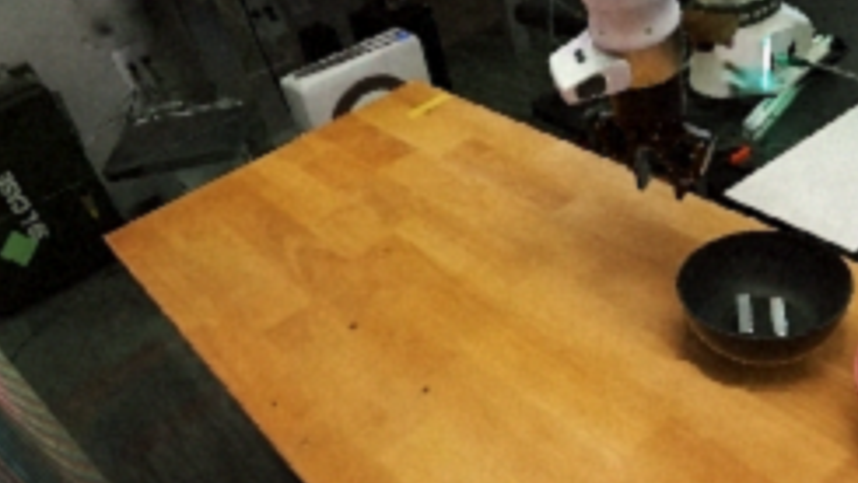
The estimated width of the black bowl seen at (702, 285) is 0.170m.
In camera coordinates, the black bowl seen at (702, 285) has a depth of 0.906m.
